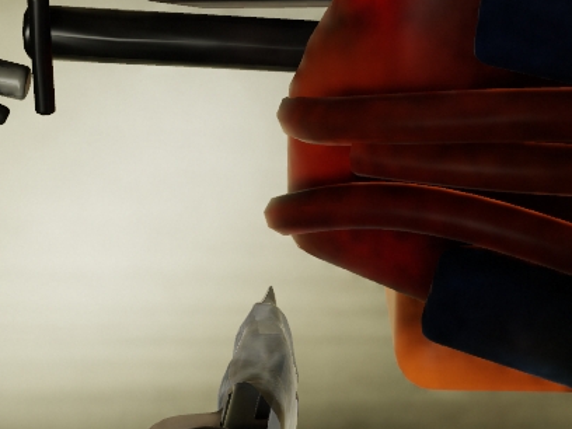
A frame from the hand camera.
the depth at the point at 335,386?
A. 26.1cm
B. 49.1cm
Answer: A. 26.1cm
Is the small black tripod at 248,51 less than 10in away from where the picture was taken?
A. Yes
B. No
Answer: A. Yes
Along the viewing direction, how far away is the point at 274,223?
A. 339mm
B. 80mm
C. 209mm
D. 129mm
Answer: D. 129mm
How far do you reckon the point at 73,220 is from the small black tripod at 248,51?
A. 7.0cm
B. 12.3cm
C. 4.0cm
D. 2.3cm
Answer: B. 12.3cm
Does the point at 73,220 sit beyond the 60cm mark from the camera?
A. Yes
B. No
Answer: B. No
